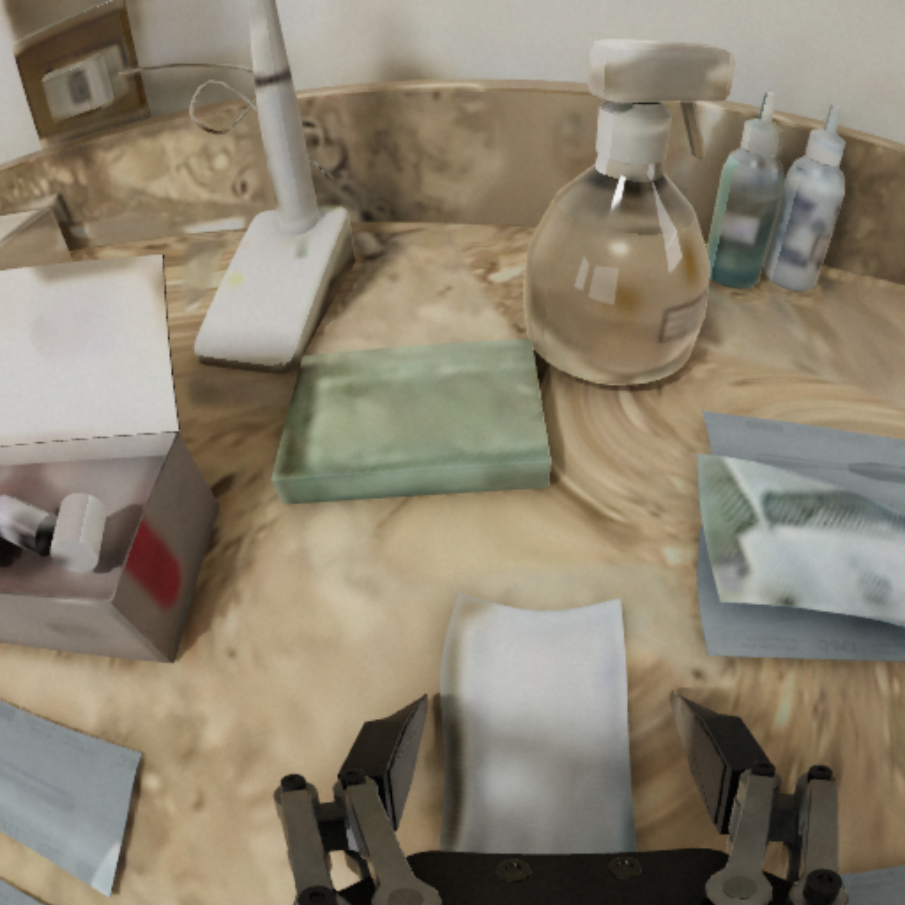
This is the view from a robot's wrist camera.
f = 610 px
Operator: The short white pouch seen at (x=539, y=676) and the green glass slab: which of them is farther from the lens? Return JSON.
Robot: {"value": "green glass slab"}
Operator: Jaw opening for the green glass slab (centimeters)? Return JSON.
Robot: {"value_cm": 11.1}
